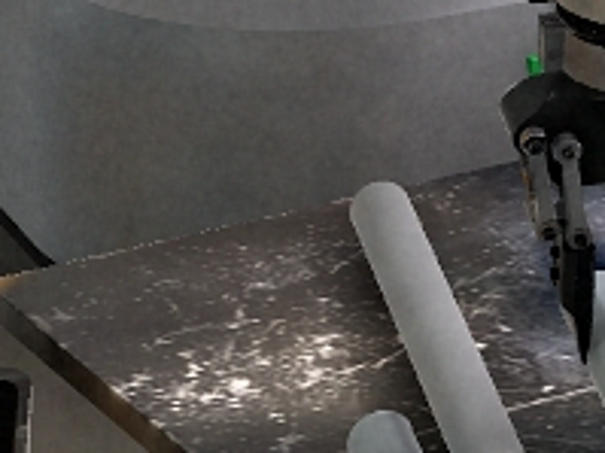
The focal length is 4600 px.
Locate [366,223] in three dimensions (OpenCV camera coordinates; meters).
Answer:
(0.028, -0.001, 1.990)

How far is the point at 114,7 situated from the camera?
2.270 m

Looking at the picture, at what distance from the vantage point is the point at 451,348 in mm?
1856

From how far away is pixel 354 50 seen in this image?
7.331ft

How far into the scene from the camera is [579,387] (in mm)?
1881

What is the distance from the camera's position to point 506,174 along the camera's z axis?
2.089 metres

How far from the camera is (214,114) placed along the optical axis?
2.241m

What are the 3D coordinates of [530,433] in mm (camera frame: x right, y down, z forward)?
(91, 83, 1844)

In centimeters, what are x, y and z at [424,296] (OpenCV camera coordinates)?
(5.0, 2.9, 190.4)

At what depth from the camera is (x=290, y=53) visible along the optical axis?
87.95 inches

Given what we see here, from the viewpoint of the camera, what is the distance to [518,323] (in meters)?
1.940

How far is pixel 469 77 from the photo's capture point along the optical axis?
2251mm
